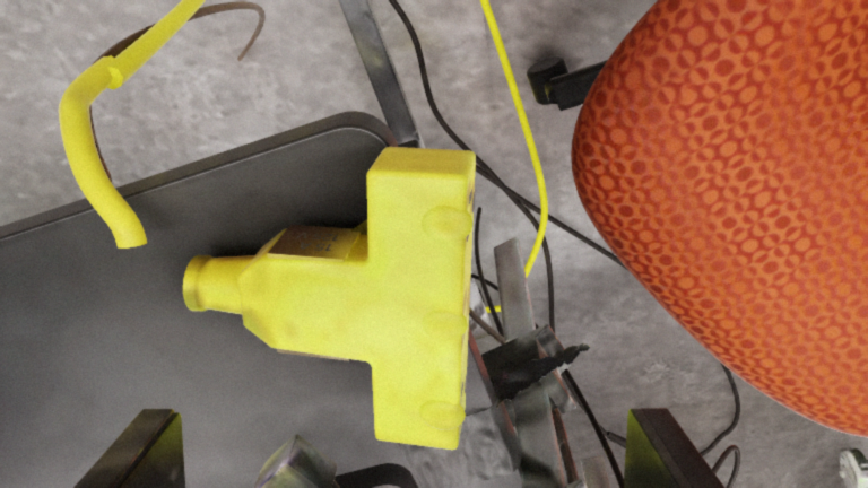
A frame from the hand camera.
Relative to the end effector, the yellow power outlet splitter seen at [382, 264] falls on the left.
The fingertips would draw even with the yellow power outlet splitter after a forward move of 91 mm.
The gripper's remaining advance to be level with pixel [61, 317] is 142 mm.
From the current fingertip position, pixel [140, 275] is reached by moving 109 mm to the left, 1 mm up and 135 mm forward.
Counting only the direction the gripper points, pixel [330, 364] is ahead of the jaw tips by 148 mm.
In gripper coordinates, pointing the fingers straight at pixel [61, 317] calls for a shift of 144 mm to the left and 18 mm down.
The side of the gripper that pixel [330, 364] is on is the left.
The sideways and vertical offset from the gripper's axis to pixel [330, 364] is 38 mm to the left and 40 mm down.
